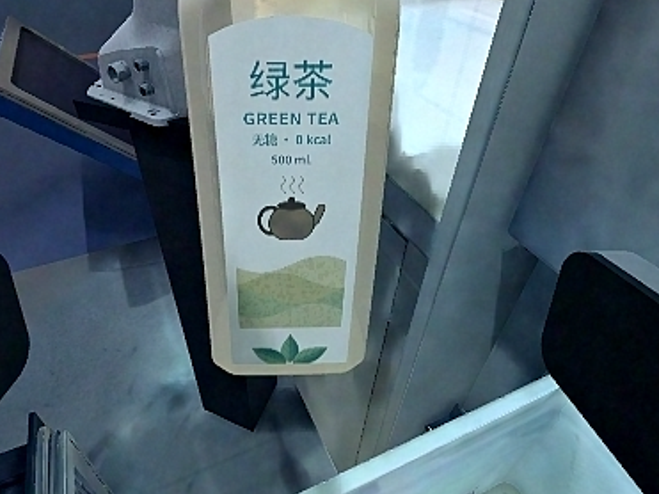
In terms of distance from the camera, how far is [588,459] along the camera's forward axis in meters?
0.38

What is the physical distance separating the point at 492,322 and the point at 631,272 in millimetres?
428

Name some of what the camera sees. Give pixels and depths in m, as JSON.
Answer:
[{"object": "drink bottle", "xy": [265, 102], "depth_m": 0.107}]

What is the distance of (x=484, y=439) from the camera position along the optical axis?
0.35 m

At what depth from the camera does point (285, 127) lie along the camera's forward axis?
111 millimetres

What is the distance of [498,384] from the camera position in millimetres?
503

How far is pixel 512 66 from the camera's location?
241 millimetres

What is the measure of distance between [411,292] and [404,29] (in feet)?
1.63

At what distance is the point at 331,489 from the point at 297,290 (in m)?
0.21

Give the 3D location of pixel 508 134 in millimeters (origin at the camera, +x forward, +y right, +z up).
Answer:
(277, 111, 72)

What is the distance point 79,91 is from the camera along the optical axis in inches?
45.98

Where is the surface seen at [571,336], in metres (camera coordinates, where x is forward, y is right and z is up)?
(0.069, 0.035, -0.013)

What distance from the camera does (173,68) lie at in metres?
0.47

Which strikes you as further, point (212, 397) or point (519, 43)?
point (212, 397)

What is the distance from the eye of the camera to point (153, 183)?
1.980 ft

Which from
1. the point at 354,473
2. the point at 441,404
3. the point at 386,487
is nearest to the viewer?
the point at 354,473

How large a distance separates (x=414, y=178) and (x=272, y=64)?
295mm

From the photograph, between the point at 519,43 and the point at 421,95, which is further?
the point at 421,95
